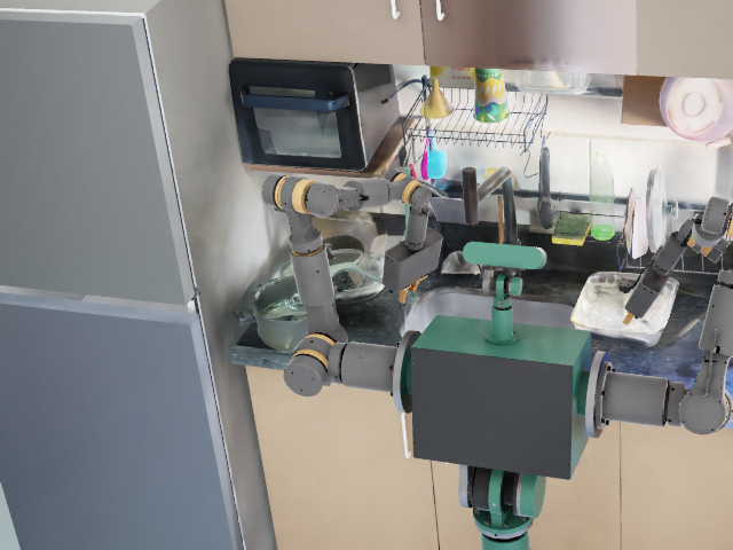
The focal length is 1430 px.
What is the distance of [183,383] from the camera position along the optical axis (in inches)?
130.93

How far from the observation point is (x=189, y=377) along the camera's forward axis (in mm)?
3310

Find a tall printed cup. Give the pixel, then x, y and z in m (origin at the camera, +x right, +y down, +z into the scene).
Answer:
(496, 99), at (0.297, -0.401, 3.271)

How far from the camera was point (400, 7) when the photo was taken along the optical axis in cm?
307.4

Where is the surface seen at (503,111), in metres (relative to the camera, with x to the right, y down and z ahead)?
(0.315, -0.375, 3.296)

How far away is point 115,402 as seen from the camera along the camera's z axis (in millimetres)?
3435

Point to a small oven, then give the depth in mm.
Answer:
(335, 99), 3170 mm

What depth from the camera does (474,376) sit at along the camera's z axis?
2.737 metres

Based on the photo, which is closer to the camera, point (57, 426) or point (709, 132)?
point (709, 132)

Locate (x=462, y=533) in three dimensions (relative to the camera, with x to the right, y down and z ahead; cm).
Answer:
(23.7, 63.9, 354.8)

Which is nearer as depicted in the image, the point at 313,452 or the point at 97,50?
the point at 97,50

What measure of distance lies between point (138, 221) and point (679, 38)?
1.207m

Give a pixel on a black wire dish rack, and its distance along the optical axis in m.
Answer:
(424, 79), 3.400 m

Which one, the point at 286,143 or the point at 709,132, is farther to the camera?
the point at 286,143

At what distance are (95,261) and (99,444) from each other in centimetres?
54.8

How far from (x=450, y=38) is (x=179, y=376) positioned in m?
0.994

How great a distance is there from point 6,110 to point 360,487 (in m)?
1.270

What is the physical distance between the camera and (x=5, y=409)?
3.577 metres

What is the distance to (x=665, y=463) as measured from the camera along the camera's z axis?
3.219 meters

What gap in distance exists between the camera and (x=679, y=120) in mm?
3108
